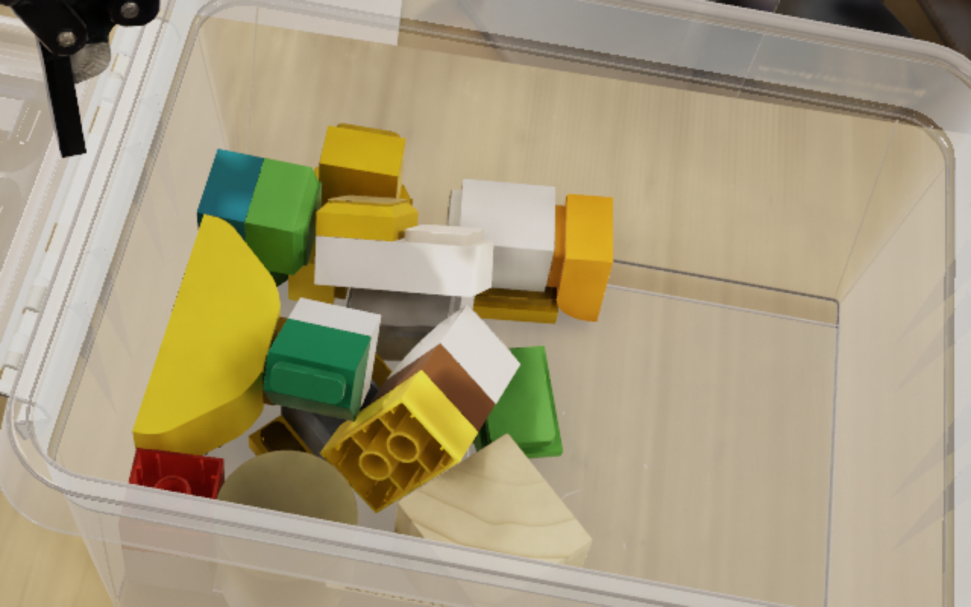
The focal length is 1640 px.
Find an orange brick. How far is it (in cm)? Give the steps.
Location: (593, 234)
Opposite edges: (554, 253), (612, 260)
Span in the image = √((612 − 554)² + (260 − 253)²) = 58 px
Physical span ≈ 2.4 cm
Depth = focal length × physical span ÷ span in the image = 1640 × 2.4 ÷ 58 = 67.9 cm
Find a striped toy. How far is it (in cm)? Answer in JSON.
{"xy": [446, 389], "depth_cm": 60.3}
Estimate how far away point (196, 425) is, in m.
0.59
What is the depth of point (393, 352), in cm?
67.0
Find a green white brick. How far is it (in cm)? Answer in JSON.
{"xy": [316, 380], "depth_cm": 57.7}
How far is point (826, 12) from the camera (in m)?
1.03
